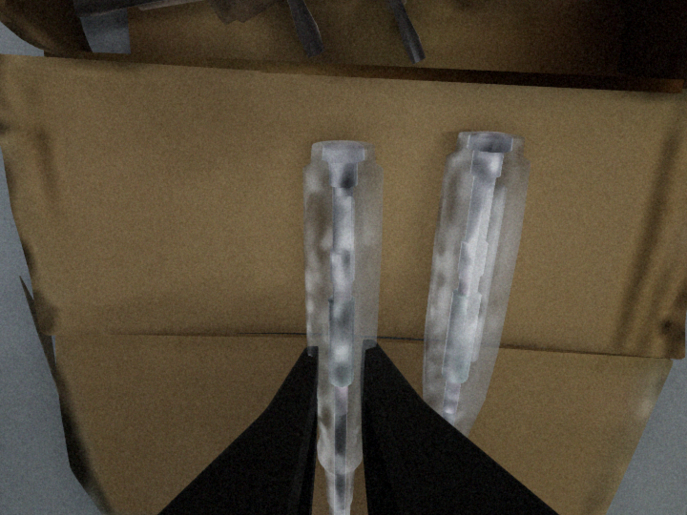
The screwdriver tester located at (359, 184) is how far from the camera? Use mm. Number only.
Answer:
85
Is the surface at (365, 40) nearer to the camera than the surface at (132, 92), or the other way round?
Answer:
surface at (132, 92)
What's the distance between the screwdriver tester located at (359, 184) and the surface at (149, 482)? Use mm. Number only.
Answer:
121
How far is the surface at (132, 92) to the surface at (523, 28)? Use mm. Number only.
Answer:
116
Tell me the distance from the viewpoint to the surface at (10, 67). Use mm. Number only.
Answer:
92
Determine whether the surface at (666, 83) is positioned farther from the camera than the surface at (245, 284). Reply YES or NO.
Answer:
NO
